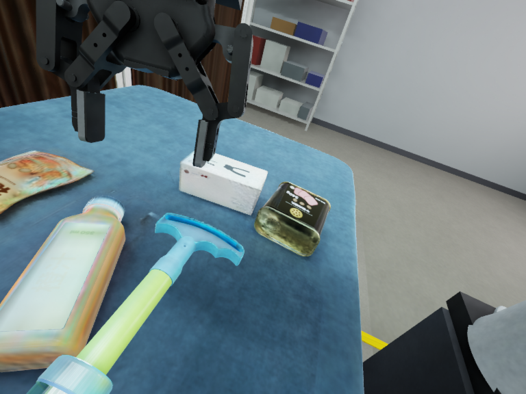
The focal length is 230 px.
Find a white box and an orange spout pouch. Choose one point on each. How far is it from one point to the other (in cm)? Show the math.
White box: pixel (219, 175), depth: about 34.8 cm
Orange spout pouch: pixel (51, 174), depth: about 31.0 cm
Difference across the image: about 21.8 cm
Depth difference = 34.8 - 31.0 = 3.8 cm
Straight-line distance = sqrt(difference across the image^2 + depth difference^2) = sqrt(21.8^2 + 3.8^2) = 22.1 cm
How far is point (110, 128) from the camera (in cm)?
47.8
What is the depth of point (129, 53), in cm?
15.9
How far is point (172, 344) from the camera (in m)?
0.212
